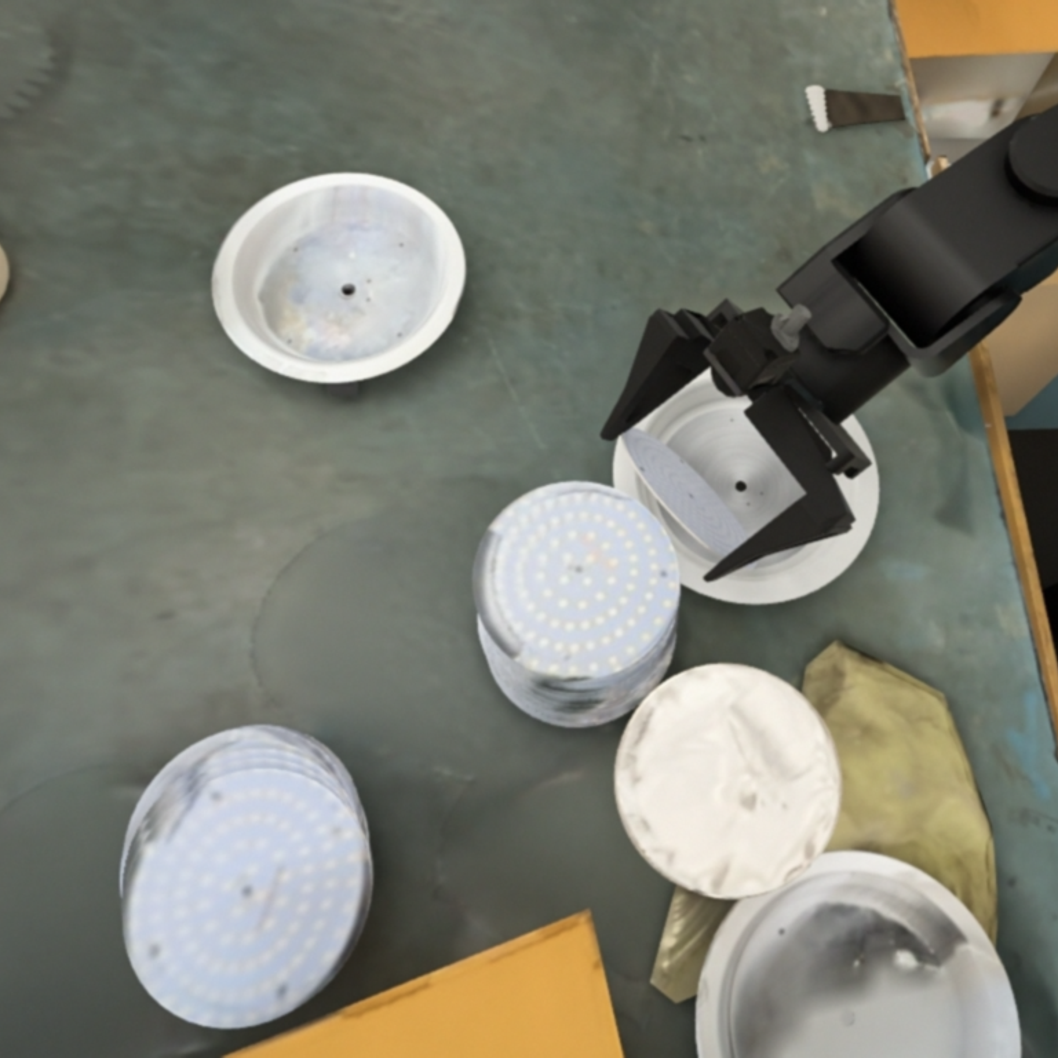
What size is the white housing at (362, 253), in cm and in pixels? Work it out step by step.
Actual span ≈ 16.5 cm
Edge pixels: (255, 360), (422, 194)
Span in the image = √((422 − 255)² + (360 − 194)²) = 235 px
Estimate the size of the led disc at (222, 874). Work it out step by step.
Actual span ≈ 10.9 cm
Edge pixels: (163, 815), (329, 980)
Span in the image = √((329 − 163)² + (980 − 815)²) = 234 px
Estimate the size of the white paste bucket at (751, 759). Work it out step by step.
Actual span ≈ 10.9 cm
Edge pixels: (728, 664), (728, 899)
Span in the image = 899 − 664 = 235 px
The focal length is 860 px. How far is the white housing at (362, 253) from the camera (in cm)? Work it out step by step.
Depth = focal length × actual span / span in the image = 860 × 16.5 / 235 = 60.4 cm
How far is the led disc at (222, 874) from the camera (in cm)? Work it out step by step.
Depth = focal length × actual span / span in the image = 860 × 10.9 / 234 = 40.1 cm
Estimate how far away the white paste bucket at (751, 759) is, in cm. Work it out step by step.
Depth = focal length × actual span / span in the image = 860 × 10.9 / 235 = 39.9 cm
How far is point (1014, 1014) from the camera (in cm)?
44.7
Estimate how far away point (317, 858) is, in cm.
40.1
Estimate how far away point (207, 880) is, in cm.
39.5
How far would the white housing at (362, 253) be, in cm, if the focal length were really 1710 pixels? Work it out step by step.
Depth = focal length × actual span / span in the image = 1710 × 16.5 / 235 = 120.1 cm
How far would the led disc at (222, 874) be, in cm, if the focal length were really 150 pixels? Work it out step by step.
Depth = focal length × actual span / span in the image = 150 × 10.9 / 234 = 7.0 cm
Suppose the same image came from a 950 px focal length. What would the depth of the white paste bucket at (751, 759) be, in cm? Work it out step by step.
Depth = focal length × actual span / span in the image = 950 × 10.9 / 235 = 44.1 cm
